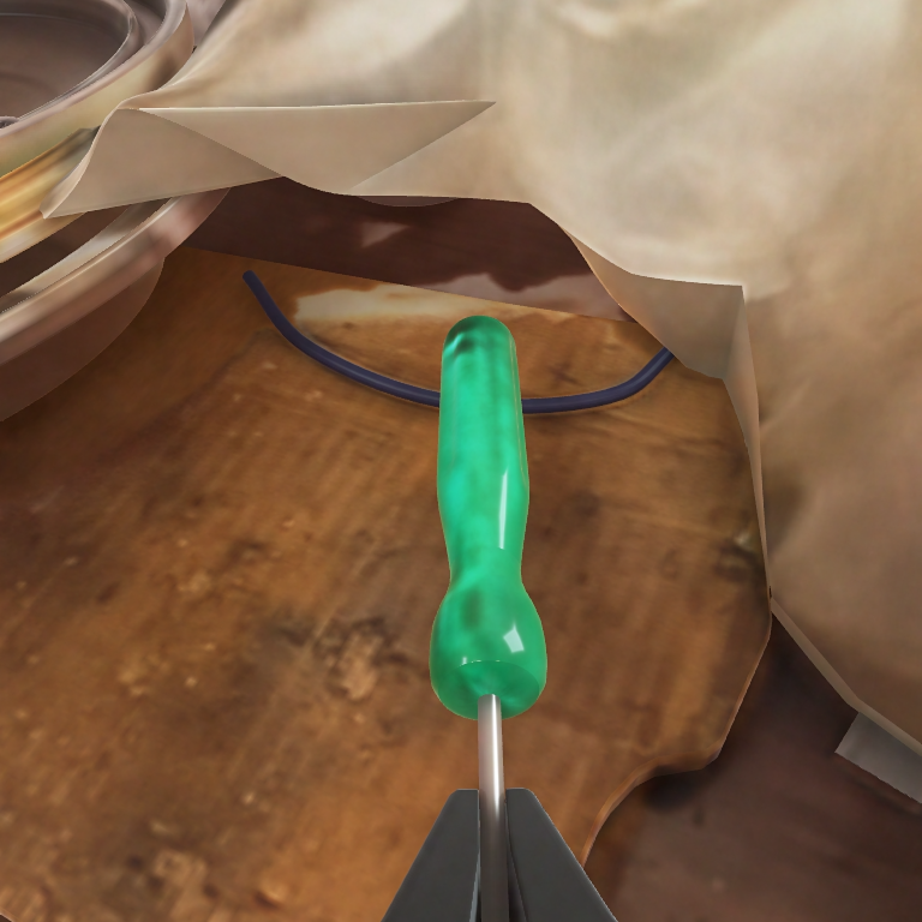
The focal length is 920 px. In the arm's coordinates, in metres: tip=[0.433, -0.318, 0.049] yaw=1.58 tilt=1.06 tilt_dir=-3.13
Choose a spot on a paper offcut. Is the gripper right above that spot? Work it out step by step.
Paper offcut: at (874, 740)
Spot straight below the gripper: below the picture
Offset right in the picture ~ 0.075 m
Offset up in the picture ~ 0.034 m
Picture right, in the arm's axes = (cos(yaw), sin(yaw)) = (cos(1.58), sin(1.58)) = (-0.009, 1.000)
Picture up, in the arm's axes = (-sin(yaw), cos(yaw)) = (-1.000, -0.009)
Move = offset right * picture right + offset up * picture up = 0.075 * (-0.009, 1.000) + 0.034 * (-1.000, -0.009) = (-0.035, 0.075) m
New position = tip + move = (0.433, -0.318) + (-0.035, 0.075) = (0.398, -0.243) m
Distance to move = sqrt((-0.035)**2 + 0.075**2) = 0.083 m
Lined up (within 0.02 m)? 0.083 >= 0.02, so no
